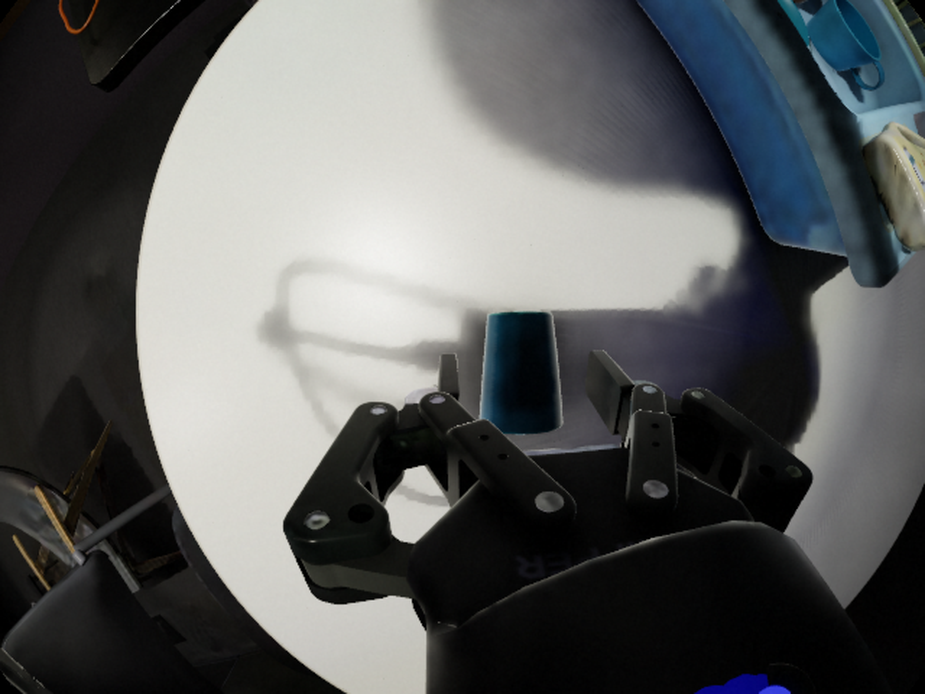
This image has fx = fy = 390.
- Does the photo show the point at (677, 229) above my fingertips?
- yes
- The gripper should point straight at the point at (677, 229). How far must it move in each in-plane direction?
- 9.8 centimeters to the right, 6.4 centimeters up
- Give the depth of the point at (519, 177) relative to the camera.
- 18.9 centimeters
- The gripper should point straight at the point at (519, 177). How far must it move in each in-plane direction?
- 0.5 centimeters to the right, 8.5 centimeters up
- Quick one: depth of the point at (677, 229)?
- 19.3 centimeters
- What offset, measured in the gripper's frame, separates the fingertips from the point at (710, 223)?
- 12.4 centimeters to the right, 7.0 centimeters up, 4.5 centimeters forward
